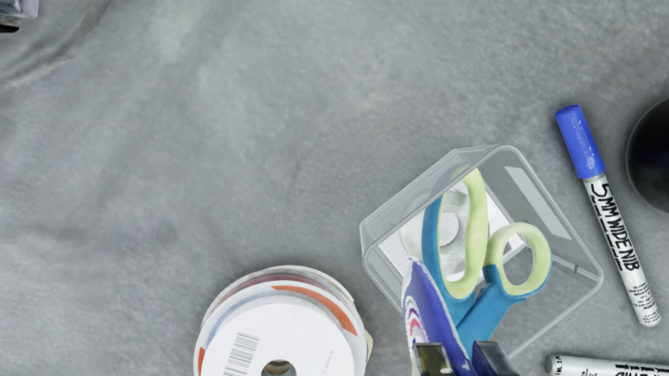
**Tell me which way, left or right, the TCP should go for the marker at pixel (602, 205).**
Right

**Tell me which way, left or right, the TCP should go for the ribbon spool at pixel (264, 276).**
Left

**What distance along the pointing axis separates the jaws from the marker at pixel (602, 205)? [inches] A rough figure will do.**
Approximately 9 inches

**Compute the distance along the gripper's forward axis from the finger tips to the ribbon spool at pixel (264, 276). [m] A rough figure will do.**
Approximately 0.19 metres

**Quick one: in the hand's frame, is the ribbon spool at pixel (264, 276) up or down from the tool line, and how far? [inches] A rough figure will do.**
Down 1 inch

